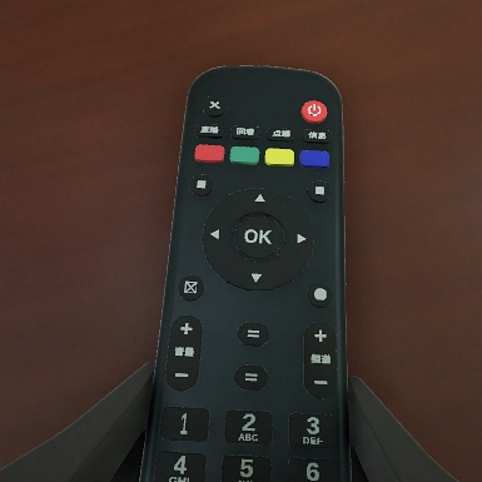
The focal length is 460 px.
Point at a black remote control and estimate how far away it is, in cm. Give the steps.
Pixel: (281, 342)
Opposite edges: (165, 282), (345, 282)
Apparent size = 345 - 165 = 180 px
Actual size ≈ 4.1 cm
Depth = focal length × actual size / apparent size = 460 × 4.1 / 180 = 10.5 cm
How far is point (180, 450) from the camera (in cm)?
9.1
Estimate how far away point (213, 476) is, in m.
0.090
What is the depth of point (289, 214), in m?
0.110
